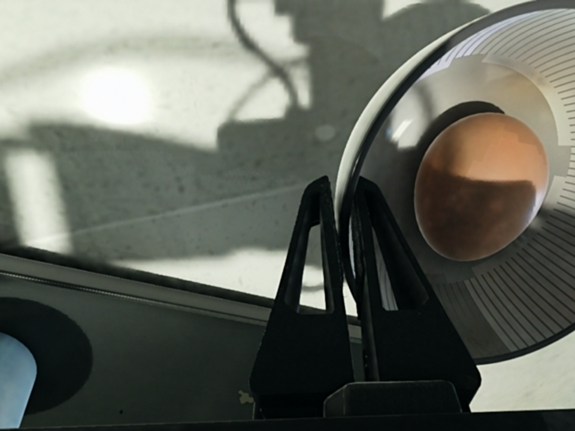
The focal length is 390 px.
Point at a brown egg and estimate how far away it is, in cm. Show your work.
Location: (481, 154)
Endpoints: (444, 256), (514, 117)
Size in pixels = √((514 − 444)² + (256 − 117)²) = 156 px
Actual size ≈ 5.2 cm
Distance from the camera = focal length × actual size / size in pixels = 390 × 5.2 / 156 = 13.0 cm
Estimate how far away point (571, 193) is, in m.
0.159
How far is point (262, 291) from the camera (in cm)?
24.1
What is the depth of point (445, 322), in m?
0.074
